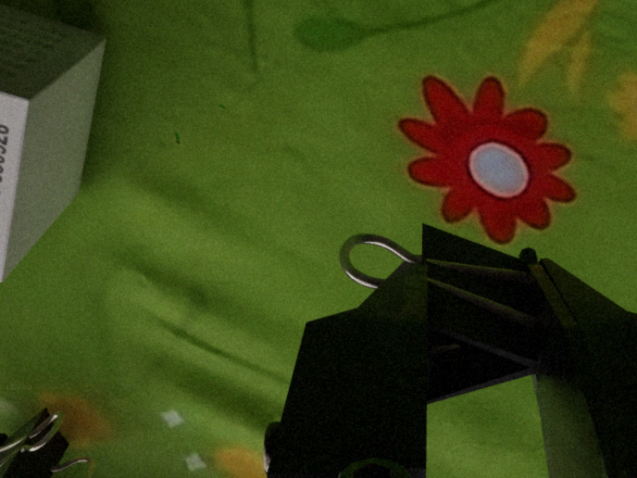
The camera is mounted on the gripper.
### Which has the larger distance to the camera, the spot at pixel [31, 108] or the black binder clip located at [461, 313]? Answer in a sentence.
Of the spot at pixel [31, 108] and the black binder clip located at [461, 313], the camera is farther from the spot at pixel [31, 108].

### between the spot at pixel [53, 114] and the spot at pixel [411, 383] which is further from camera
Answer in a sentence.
When the spot at pixel [53, 114] and the spot at pixel [411, 383] are compared by camera distance, the farther is the spot at pixel [53, 114].

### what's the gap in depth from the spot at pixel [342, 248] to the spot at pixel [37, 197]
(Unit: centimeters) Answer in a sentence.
Along the optical axis, the spot at pixel [37, 197] is offset behind the spot at pixel [342, 248] by 6.7 cm.

